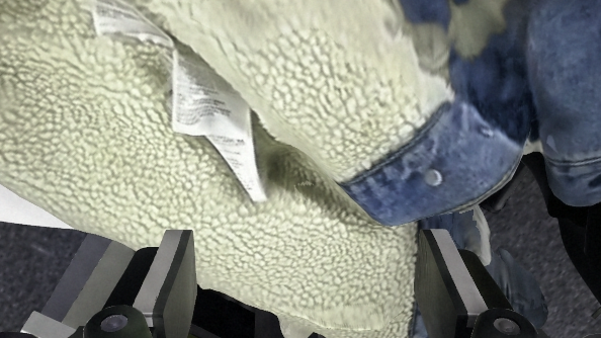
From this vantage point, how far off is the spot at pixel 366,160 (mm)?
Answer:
Around 261 mm.
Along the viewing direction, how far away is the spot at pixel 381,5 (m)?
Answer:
Estimated at 0.274 m.
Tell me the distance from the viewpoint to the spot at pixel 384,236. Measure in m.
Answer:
The camera is 0.328 m from the spot at pixel 384,236.
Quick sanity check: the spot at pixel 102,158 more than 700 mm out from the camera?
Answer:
nope
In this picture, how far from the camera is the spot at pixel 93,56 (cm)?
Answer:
Roughly 27.2 cm.
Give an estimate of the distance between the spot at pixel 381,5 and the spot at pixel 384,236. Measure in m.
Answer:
Looks like 0.137 m.
